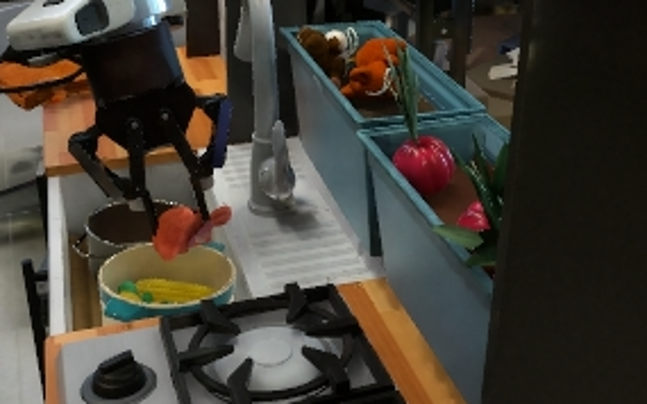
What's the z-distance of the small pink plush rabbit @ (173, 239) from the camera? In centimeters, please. 79.7 centimeters
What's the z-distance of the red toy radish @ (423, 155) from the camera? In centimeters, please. 61.1 centimeters
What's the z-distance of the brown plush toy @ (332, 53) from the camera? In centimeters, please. 85.1 centimeters
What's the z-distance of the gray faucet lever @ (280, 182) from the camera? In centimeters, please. 84.5 centimeters
